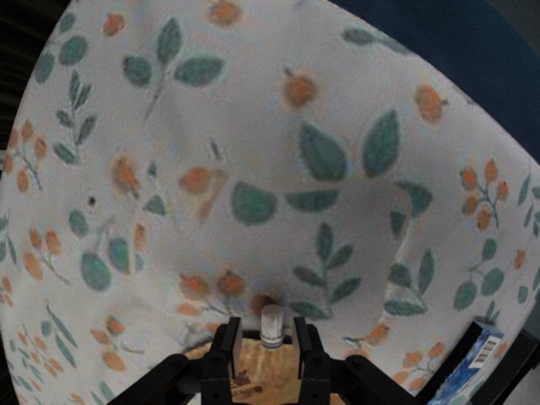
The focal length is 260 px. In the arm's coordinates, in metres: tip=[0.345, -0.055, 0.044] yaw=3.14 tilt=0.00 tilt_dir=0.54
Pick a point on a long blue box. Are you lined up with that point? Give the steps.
Long blue box: pixel (480, 346)
Going straight down, the gripper lands at: (267, 323)
Error right in the image ≈ 0.205 m
Error up in the image ≈ -0.060 m
Image right, in the arm's axes = (cos(yaw), sin(yaw)) = (cos(3.14), sin(3.14)) = (-1.000, 0.002)
Image up, in the arm's axes = (-sin(yaw), cos(yaw)) = (-0.002, -1.000)
Move = error right × image right + error up × image up = 0.205 × (-1.000, 0.002) + (-0.060) × (-0.002, -1.000) = (-0.205, 0.060) m
New position = tip + move = (0.345, -0.055) + (-0.205, 0.060) = (0.140, 0.005) m
Distance to move = √((-0.205)² + 0.060²) = 0.214 m
Lined up (within 0.02 m)? 0.214 ≥ 0.02, so no
